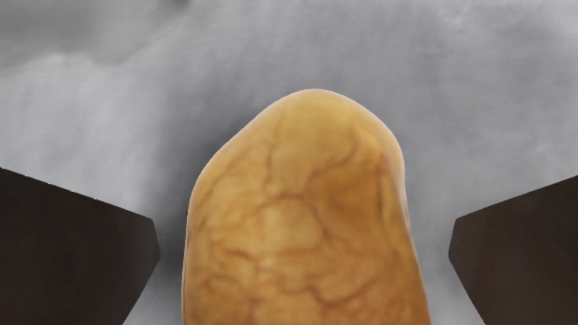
Along the viewing direction, how far away is pixel [99, 172]? Answer: 12.4 centimeters
Seen from my wrist camera, is pixel [574, 17] above or below my line, and how far? Answer: up 4.4 centimeters
Determine the left-right offset of pixel [172, 37] from the fingertips. Answer: left 5.2 centimeters
Relative to the TCP, is pixel [99, 172] off to the right? (yes/no) Answer: no
how far forward must the claw go to be level with pixel [574, 17] Answer: 8.4 centimeters
Is the gripper currently to the right of pixel [574, 17], so that it must move left? (yes/no) Answer: no
How deep is pixel [172, 37] relative to the fingertips, in the gripper's pointing direction? Answer: 7.7 centimeters
